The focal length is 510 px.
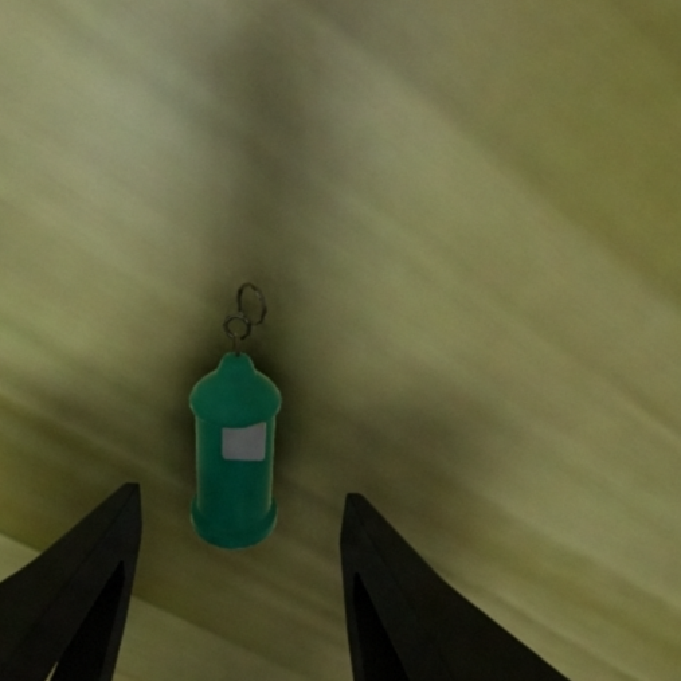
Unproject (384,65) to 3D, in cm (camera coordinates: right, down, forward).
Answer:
(0.6, -4.7, 8.8)

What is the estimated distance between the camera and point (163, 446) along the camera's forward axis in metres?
0.115

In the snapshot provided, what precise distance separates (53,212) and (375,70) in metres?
0.064

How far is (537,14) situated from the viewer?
0.088 m

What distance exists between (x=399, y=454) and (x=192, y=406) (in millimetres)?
53

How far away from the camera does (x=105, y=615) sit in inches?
3.40

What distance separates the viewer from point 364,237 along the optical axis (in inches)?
3.95

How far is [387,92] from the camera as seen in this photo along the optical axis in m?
0.090

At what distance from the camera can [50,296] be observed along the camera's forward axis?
0.312ft

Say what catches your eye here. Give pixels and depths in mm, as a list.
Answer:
- green charm (226, 395): 93 mm

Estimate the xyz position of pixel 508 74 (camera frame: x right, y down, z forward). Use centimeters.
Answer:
(2.6, -4.6, 9.2)

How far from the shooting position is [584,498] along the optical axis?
138 millimetres

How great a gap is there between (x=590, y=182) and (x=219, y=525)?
9.6 cm

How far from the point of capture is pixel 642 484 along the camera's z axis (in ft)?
0.453

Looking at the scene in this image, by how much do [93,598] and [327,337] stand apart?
2.48 inches
